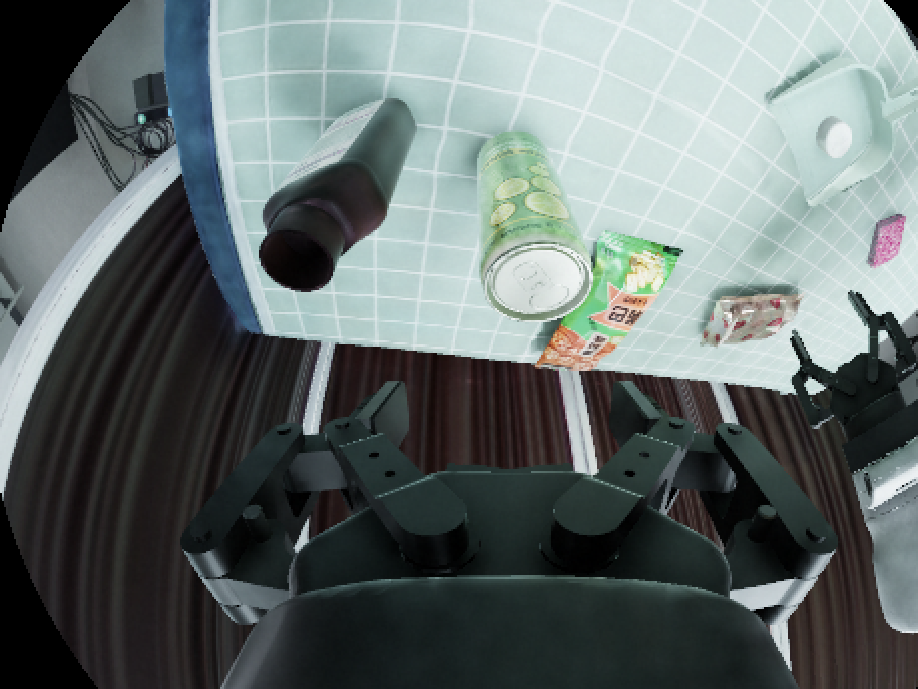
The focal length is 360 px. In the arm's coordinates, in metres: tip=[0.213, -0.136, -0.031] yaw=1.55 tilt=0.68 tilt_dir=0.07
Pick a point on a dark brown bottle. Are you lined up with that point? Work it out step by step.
Dark brown bottle: pixel (361, 147)
Going straight down, the gripper lands at: (501, 301)
Gap right in the picture ≈ -0.064 m
Gap up in the picture ≈ 0.074 m
Picture right, in the arm's axes = (cos(yaw), sin(yaw)) = (cos(1.55), sin(1.55)) = (0.021, 1.000)
Picture up, in the arm's axes = (-sin(yaw), cos(yaw)) = (-1.000, 0.021)
Move = gap right × picture right + gap up × picture up = -0.064 × (0.021, 1.000) + 0.074 × (-1.000, 0.021) = (-0.075, -0.062) m
New position = tip + move = (0.213, -0.136) + (-0.075, -0.062) = (0.138, -0.198) m
Distance to move = √((-0.075)² + (-0.062)²) = 0.097 m
Lined up (within 0.02 m)? 0.097 ≥ 0.02, so no
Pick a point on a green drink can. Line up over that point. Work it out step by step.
Green drink can: pixel (524, 215)
Going straight down, the gripper lands at: (501, 301)
Gap right in the picture ≈ 0.012 m
Gap up in the picture ≈ 0.039 m
Picture right, in the arm's axes = (cos(yaw), sin(yaw)) = (cos(1.55), sin(1.55)) = (0.021, 1.000)
Picture up, in the arm's axes = (-sin(yaw), cos(yaw)) = (-1.000, 0.021)
Move = gap right × picture right + gap up × picture up = 0.012 × (0.021, 1.000) + 0.039 × (-1.000, 0.021) = (-0.039, 0.013) m
New position = tip + move = (0.213, -0.136) + (-0.039, 0.013) = (0.174, -0.123) m
Distance to move = √((-0.039)² + 0.013²) = 0.041 m
Lined up before moving (within 0.02 m)? 0.041 ≥ 0.02, so no
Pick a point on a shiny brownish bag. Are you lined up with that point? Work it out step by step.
Shiny brownish bag: pixel (730, 323)
Going straight down, the gripper lands at: (501, 301)
Gap right in the picture ≈ 0.285 m
Gap up in the picture ≈ -0.159 m
Picture right, in the arm's axes = (cos(yaw), sin(yaw)) = (cos(1.55), sin(1.55)) = (0.021, 1.000)
Picture up, in the arm's axes = (-sin(yaw), cos(yaw)) = (-1.000, 0.021)
Move = gap right × picture right + gap up × picture up = 0.285 × (0.021, 1.000) + (-0.159) × (-1.000, 0.021) = (0.165, 0.282) m
New position = tip + move = (0.213, -0.136) + (0.165, 0.282) = (0.378, 0.146) m
Distance to move = √(0.165² + 0.282²) = 0.327 m
Lined up (within 0.02 m)? 0.327 ≥ 0.02, so no
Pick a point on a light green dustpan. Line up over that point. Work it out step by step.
Light green dustpan: pixel (790, 117)
Going straight down, the gripper lands at: (501, 301)
Gap right in the picture ≈ 0.261 m
Gap up in the picture ≈ 0.093 m
Picture right, in the arm's axes = (cos(yaw), sin(yaw)) = (cos(1.55), sin(1.55)) = (0.021, 1.000)
Picture up, in the arm's axes = (-sin(yaw), cos(yaw)) = (-1.000, 0.021)
Move = gap right × picture right + gap up × picture up = 0.261 × (0.021, 1.000) + 0.093 × (-1.000, 0.021) = (-0.088, 0.263) m
New position = tip + move = (0.213, -0.136) + (-0.088, 0.263) = (0.125, 0.127) m
Distance to move = √((-0.088)² + 0.263²) = 0.277 m
Lined up before moving (within 0.02 m)? 0.277 ≥ 0.02, so no
